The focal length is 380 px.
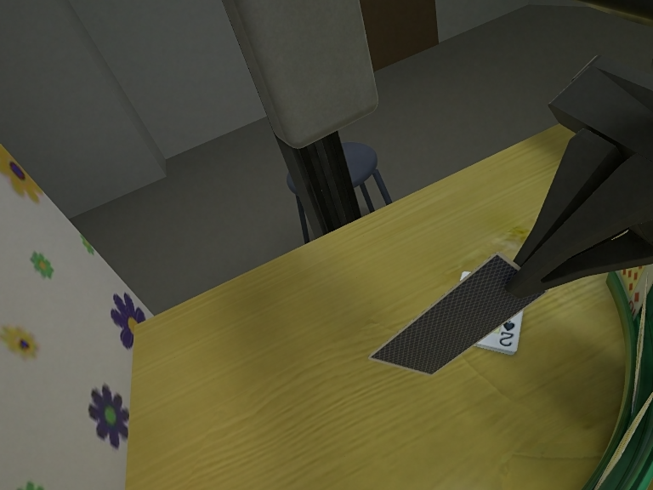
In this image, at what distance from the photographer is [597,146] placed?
157mm

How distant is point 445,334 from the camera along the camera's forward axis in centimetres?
20.8

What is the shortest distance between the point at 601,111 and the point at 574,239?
0.185 ft

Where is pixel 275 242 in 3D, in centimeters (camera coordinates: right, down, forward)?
(-24.5, -1.4, 184.1)

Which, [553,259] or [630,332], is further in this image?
[630,332]

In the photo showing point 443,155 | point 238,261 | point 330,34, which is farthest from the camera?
point 443,155

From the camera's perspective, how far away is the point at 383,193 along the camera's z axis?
4.171 feet

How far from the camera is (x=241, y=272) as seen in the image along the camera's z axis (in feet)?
5.702

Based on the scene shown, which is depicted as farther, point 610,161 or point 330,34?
point 330,34

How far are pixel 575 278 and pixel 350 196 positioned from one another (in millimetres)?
642

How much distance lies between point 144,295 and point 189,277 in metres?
0.229

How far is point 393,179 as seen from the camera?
1964 mm

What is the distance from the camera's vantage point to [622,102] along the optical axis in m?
0.158

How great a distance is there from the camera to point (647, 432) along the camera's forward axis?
243 mm

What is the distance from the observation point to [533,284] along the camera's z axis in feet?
0.613

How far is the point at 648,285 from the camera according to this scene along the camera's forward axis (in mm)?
288

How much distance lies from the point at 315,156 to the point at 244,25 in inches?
11.68

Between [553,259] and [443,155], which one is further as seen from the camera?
[443,155]

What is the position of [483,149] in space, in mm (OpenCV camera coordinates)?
(802, -489, 1944)

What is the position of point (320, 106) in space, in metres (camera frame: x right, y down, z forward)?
(-0.008, -0.206, 0.566)

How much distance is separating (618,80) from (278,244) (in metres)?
1.698

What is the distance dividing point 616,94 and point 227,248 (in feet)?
6.108

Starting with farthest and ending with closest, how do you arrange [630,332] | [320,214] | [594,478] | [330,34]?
1. [320,214]
2. [330,34]
3. [630,332]
4. [594,478]
